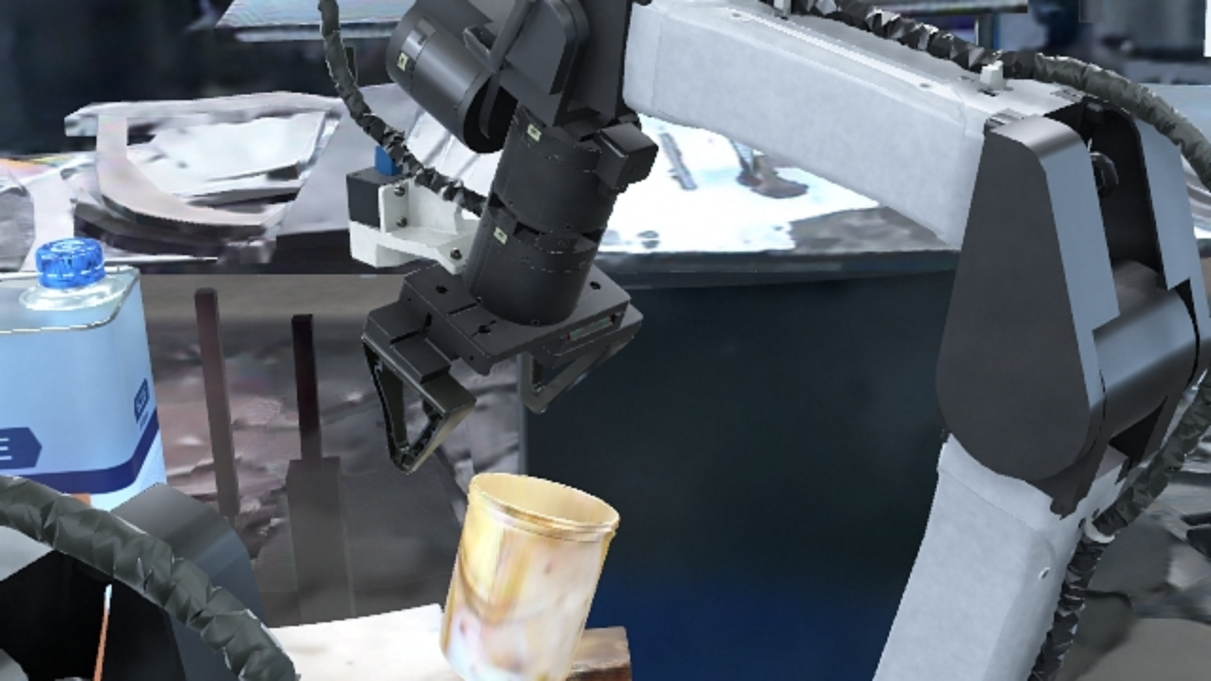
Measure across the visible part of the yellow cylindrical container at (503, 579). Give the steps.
Actual size ≈ 8.7 cm
Endpoints: (454, 569), (592, 598)
Apparent size = √((592 - 454)² + (598 - 569)²) = 141 px
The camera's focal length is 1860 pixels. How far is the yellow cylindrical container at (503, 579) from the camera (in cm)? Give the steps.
Distance = focal length × actual size / apparent size = 1860 × 8.7 / 141 = 114.8 cm
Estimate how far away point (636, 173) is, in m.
0.821
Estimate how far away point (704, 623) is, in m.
2.583
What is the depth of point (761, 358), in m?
2.466
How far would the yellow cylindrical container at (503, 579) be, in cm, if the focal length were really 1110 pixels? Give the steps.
Distance = focal length × actual size / apparent size = 1110 × 8.7 / 141 = 68.5 cm
